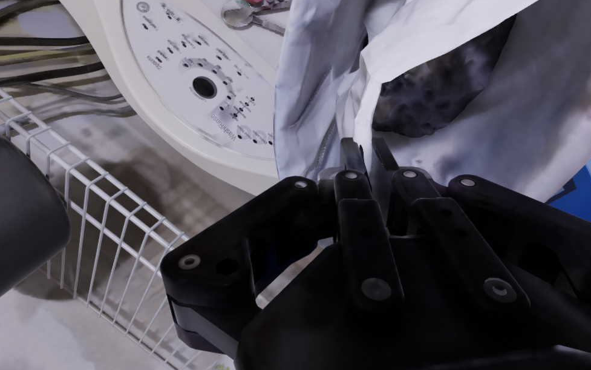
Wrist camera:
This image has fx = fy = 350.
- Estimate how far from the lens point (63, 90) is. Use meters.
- 0.749 m
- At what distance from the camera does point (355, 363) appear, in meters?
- 0.064 m
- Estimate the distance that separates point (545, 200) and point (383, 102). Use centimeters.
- 22.7 cm
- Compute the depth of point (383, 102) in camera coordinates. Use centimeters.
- 41.0 cm
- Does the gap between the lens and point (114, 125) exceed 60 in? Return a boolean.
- false
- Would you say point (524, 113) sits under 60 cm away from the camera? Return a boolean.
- true
